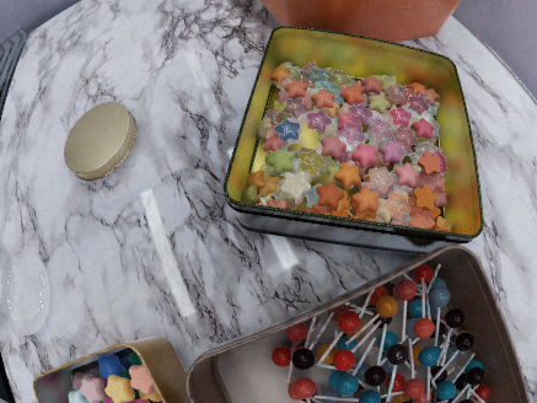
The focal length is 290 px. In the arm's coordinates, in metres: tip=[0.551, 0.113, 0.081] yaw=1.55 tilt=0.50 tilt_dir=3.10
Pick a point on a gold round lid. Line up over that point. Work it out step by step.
Gold round lid: pixel (94, 135)
Where the gripper would land: (279, 350)
Error right in the picture ≈ -0.184 m
Error up in the picture ≈ 0.168 m
Picture right, in the arm's axes = (cos(yaw), sin(yaw)) = (cos(1.55), sin(1.55)) = (0.021, 1.000)
Picture up, in the arm's axes = (-sin(yaw), cos(yaw)) = (-1.000, 0.021)
Move = error right × picture right + error up × picture up = -0.184 × (0.021, 1.000) + 0.168 × (-1.000, 0.021) = (-0.172, -0.180) m
New position = tip + move = (0.551, 0.113) + (-0.172, -0.180) = (0.379, -0.067) m
Length of the move = √((-0.172)² + (-0.180)²) = 0.249 m
Already lined up (within 0.02 m)? 0.249 ≥ 0.02, so no
